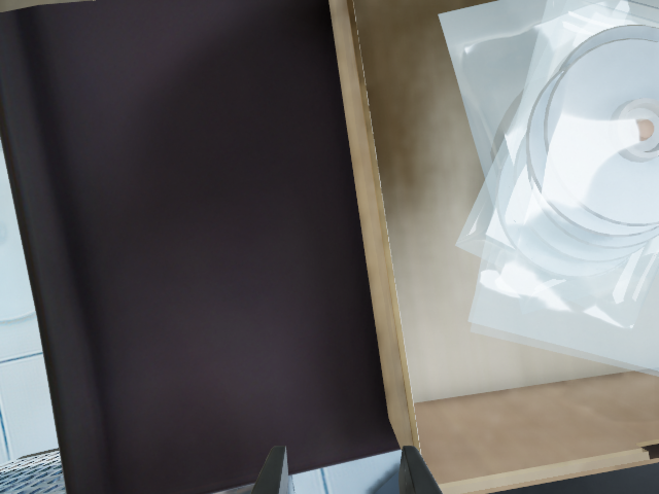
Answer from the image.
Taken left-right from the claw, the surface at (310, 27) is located 1.3 cm left.
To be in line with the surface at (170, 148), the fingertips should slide 7.7 cm left.
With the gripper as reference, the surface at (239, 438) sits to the left.
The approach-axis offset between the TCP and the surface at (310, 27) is 17.4 cm.
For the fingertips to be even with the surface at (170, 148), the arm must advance 13.8 cm.
